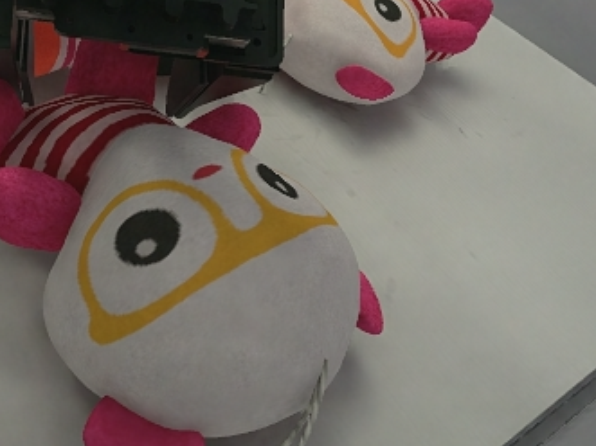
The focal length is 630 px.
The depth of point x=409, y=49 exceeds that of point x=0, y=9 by 21.4 centimeters.
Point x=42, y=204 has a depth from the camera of 21.9 centimeters.
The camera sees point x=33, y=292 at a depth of 25.8 centimeters.
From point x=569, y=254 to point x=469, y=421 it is 17.2 centimeters.
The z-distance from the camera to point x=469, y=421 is 29.0 centimeters.
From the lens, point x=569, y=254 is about 41.5 centimeters away.
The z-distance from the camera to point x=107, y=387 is 20.3 centimeters.
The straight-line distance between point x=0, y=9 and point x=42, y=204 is 6.9 centimeters.
